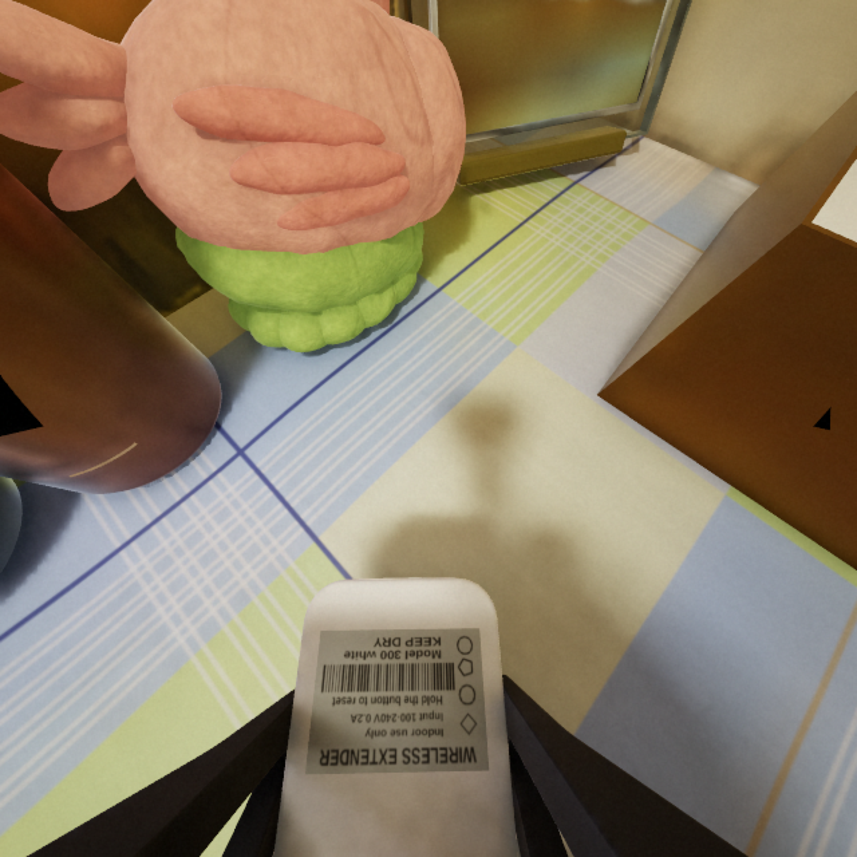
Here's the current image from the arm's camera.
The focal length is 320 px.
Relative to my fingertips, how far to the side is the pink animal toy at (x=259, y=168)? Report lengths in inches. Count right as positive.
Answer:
-2.4
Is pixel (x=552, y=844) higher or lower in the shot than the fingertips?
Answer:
lower
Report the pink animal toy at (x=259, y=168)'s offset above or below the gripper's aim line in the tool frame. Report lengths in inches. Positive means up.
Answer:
7.3
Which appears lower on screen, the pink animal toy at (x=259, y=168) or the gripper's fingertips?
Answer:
the gripper's fingertips
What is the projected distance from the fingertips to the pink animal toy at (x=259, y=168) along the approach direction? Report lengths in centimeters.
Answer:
3.6
